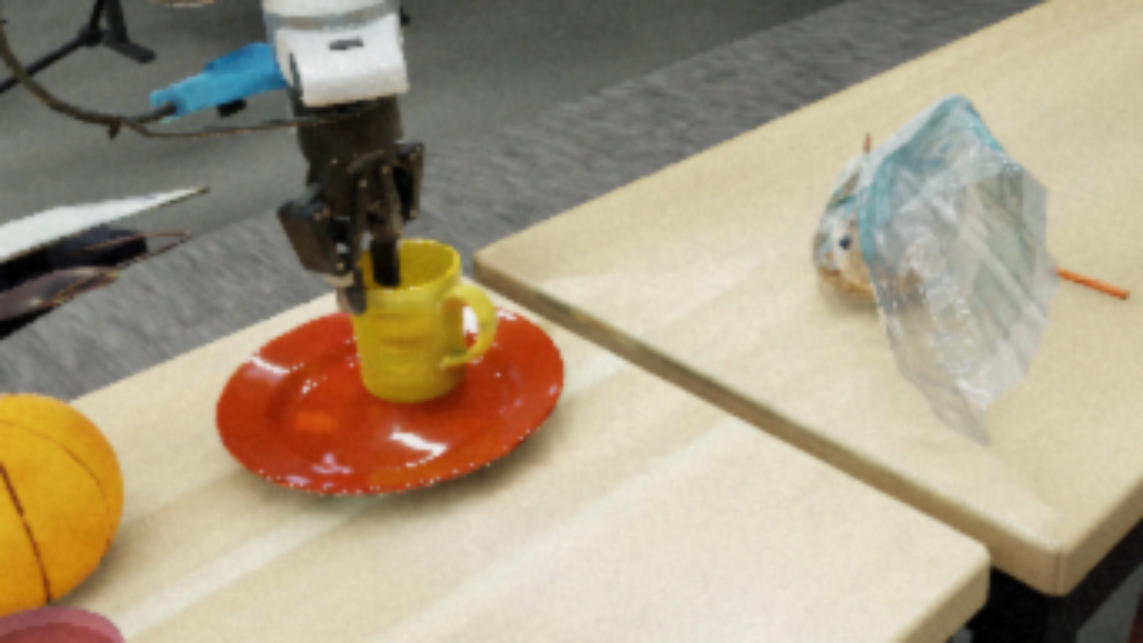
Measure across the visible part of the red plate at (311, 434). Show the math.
Physical span ~ 25.4 cm
Edge pixels: (216, 405), (559, 398)
Span in pixels = sqrt((559 - 216)**2 + (405 - 398)**2) = 343 px
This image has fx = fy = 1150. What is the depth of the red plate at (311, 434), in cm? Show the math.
Depth = focal length * physical span / span in pixels = 1150 * 25.4 / 343 = 85.2 cm
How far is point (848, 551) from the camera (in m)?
0.700
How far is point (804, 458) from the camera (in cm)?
78.7
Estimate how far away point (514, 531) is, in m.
0.739
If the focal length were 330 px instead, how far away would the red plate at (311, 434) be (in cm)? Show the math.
Depth = focal length * physical span / span in pixels = 330 * 25.4 / 343 = 24.4 cm
